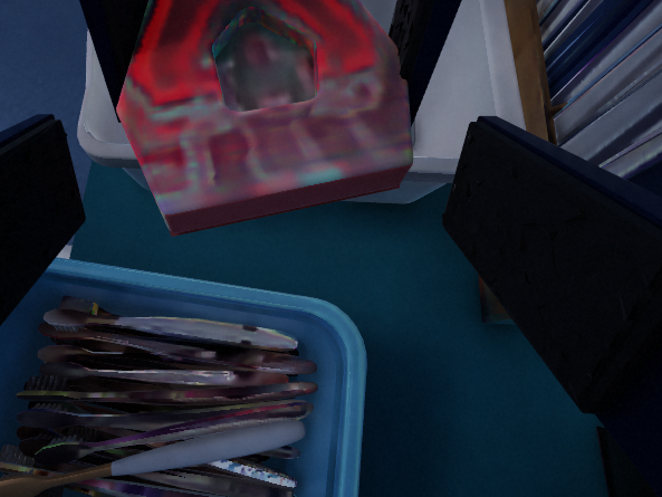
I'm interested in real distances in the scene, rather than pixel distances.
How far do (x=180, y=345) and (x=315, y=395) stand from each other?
3.59 inches

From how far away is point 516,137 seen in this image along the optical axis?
0.078 metres

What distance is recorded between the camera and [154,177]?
0.077 meters

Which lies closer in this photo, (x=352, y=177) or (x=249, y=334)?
(x=352, y=177)

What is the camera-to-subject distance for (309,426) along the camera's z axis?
0.842 ft

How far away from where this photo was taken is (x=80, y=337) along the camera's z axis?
235 millimetres

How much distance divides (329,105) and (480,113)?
0.234 meters

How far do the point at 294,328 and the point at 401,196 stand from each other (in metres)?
0.151

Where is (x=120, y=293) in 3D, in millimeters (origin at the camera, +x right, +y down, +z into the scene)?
(-128, 27, 217)

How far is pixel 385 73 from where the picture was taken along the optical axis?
10.0 centimetres

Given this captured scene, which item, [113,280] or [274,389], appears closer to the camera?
[113,280]

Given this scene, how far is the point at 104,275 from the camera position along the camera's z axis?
0.648 ft

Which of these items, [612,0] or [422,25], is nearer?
[422,25]

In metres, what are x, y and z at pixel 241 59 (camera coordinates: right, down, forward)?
(-0.025, -0.052, 0.102)

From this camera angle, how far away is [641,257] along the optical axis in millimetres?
52

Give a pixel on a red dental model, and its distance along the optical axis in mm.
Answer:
(219, 102), 88 mm

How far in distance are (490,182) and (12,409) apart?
0.303m

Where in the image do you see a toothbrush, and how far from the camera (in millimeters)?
[269,362], 250 millimeters

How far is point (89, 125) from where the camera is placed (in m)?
0.239
